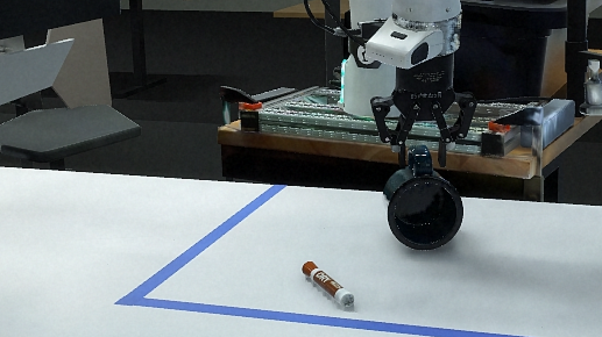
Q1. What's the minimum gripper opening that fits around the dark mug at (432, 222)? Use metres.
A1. 0.1

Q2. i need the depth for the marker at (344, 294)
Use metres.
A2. 1.1

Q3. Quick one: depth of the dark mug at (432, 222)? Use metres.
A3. 1.4

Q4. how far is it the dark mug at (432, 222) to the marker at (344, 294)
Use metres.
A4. 0.3

